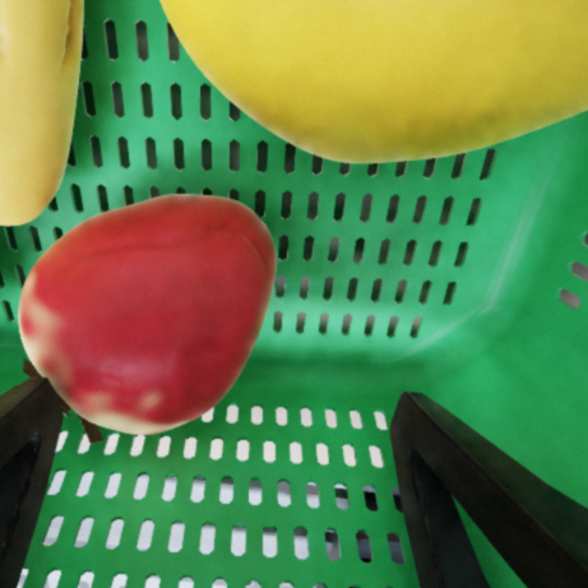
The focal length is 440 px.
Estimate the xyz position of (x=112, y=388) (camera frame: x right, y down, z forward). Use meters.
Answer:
(-0.036, 0.019, 0.083)

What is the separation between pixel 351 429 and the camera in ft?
0.422

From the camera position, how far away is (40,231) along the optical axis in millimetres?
117

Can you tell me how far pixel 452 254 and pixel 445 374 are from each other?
37mm

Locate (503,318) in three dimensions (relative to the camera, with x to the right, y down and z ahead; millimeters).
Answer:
(59, 8, 135)

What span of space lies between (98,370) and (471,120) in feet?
0.243

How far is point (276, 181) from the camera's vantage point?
4.56 inches

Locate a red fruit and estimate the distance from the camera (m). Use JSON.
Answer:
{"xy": [170, 288], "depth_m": 0.082}

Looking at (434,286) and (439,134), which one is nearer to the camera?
(439,134)

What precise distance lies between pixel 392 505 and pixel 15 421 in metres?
0.089

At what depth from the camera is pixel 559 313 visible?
119 mm

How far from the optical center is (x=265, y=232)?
10.0cm

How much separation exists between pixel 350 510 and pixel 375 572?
0.048 feet

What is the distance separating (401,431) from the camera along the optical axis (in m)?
0.097

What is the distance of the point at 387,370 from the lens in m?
0.144

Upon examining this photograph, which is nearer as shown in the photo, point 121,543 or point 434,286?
point 121,543

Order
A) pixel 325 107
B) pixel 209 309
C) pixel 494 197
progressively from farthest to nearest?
pixel 494 197 > pixel 209 309 > pixel 325 107

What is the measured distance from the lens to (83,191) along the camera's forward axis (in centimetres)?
11.3
